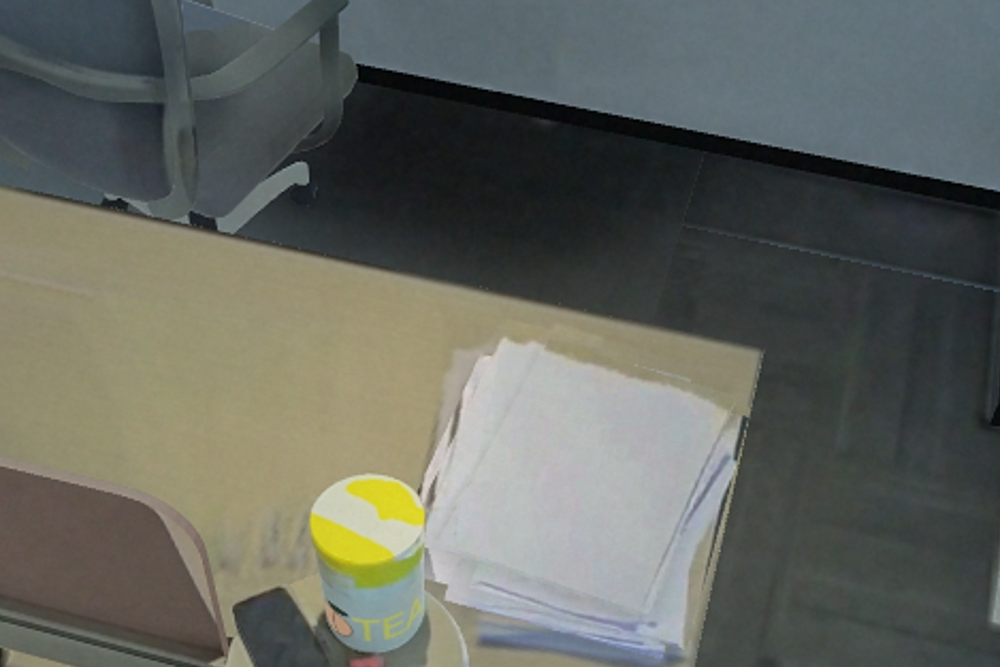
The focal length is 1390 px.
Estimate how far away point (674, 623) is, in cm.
128.2
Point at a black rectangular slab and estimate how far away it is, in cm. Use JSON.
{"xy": [276, 631], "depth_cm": 106.9}
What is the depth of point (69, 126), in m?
2.036
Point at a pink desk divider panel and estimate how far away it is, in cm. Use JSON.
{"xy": [167, 593], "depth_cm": 105.3}
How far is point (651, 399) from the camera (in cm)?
144.3
